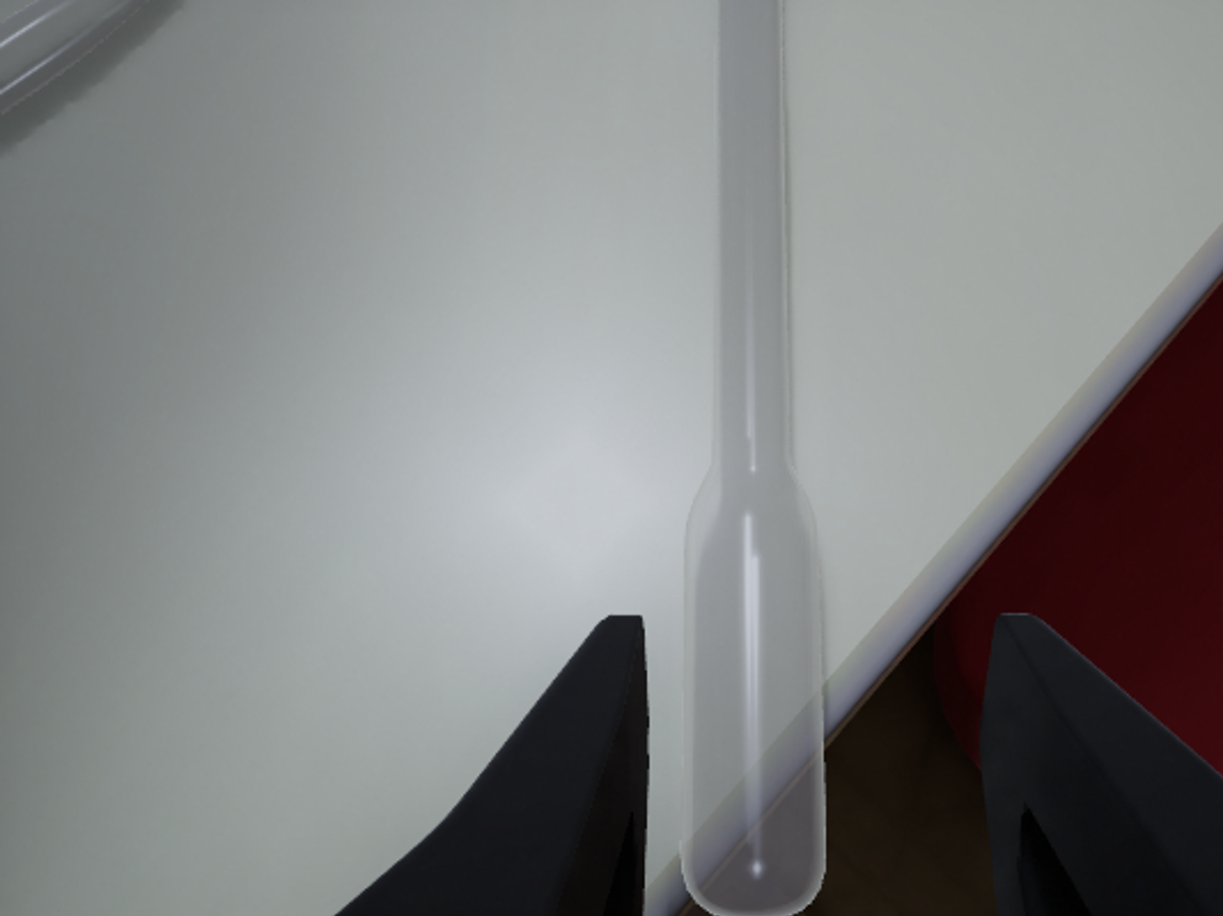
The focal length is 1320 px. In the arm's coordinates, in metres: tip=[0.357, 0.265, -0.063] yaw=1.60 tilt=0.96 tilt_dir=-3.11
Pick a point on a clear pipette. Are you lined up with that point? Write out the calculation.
Clear pipette: pixel (730, 786)
Spot straight below the gripper: (801, 721)
Offset right in the picture ~ -0.007 m
Offset up in the picture ~ -0.007 m
Picture right, in the arm's axes = (cos(yaw), sin(yaw)) = (cos(1.60), sin(1.60)) = (-0.029, 1.000)
Picture up, in the arm's axes = (-sin(yaw), cos(yaw)) = (-1.000, -0.029)
Move = offset right * picture right + offset up * picture up = -0.007 * (-0.029, 1.000) + (-0.007) * (-1.000, -0.029) = (0.007, -0.007) m
New position = tip + move = (0.357, 0.265) + (0.007, -0.007) = (0.364, 0.258) m
Distance to move = sqrt(0.007**2 + (-0.007)**2) = 0.010 m
Lined up (within 0.02 m)? 0.010 < 0.02, so yes
